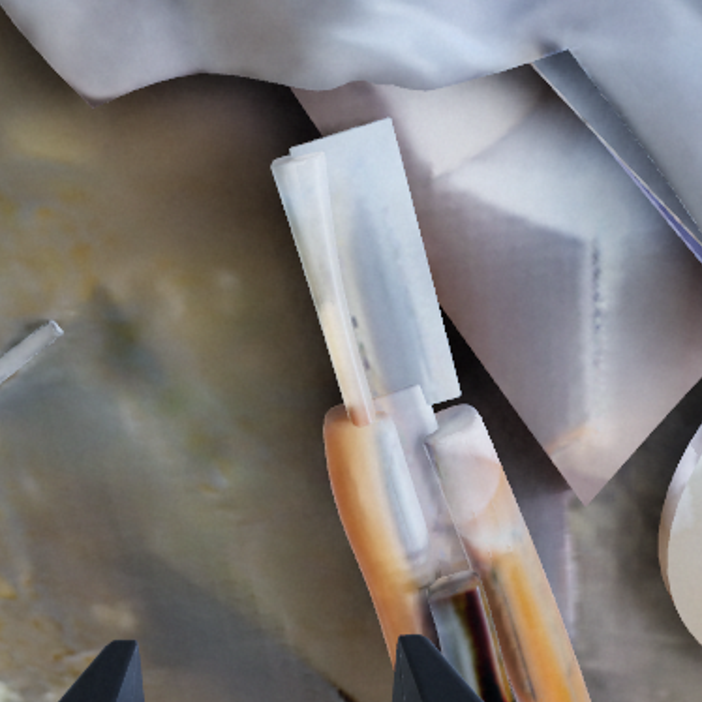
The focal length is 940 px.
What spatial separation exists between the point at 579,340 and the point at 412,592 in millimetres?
51

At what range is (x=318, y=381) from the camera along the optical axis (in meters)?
0.168

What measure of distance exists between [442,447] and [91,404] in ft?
0.212

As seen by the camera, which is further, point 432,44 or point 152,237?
point 152,237

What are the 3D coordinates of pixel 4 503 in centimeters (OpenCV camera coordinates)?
(-6.7, 3.0, 17.8)

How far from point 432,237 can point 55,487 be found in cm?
8.6

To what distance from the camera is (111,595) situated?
0.184 meters

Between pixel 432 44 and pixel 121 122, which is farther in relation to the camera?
pixel 121 122

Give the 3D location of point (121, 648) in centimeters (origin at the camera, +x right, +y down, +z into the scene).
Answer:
(-2.4, 3.1, 9.7)

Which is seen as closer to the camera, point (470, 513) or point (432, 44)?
point (432, 44)

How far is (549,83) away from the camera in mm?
140

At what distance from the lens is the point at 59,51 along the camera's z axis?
136 mm

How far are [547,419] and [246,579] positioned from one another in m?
0.066

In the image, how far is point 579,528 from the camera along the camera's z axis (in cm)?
17.7

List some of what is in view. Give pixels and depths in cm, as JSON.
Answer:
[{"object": "orange utility knife", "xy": [425, 573], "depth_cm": 16.1}]

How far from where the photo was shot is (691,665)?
186 mm

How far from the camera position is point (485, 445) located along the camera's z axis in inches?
6.20

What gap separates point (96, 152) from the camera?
156 millimetres
